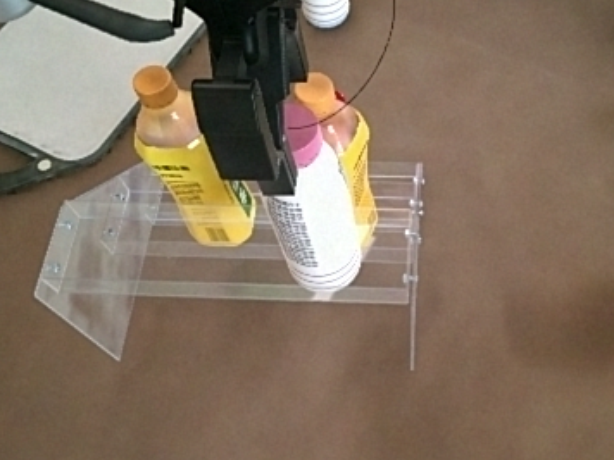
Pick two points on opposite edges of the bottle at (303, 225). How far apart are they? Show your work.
Actual size ≈ 5.9 cm
Opposite edges: (276, 237), (351, 206)
Size in the image = √((351 - 276)² + (237 - 206)²) = 81 px
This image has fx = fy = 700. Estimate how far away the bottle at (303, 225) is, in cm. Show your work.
Depth = focal length · actual size / size in the image = 700 · 5.9 / 81 = 51.0 cm
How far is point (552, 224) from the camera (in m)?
0.791
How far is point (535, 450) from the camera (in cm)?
67.9
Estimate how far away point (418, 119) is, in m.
0.863
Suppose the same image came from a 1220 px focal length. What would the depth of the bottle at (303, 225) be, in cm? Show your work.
Depth = focal length · actual size / size in the image = 1220 · 5.9 / 81 = 88.9 cm
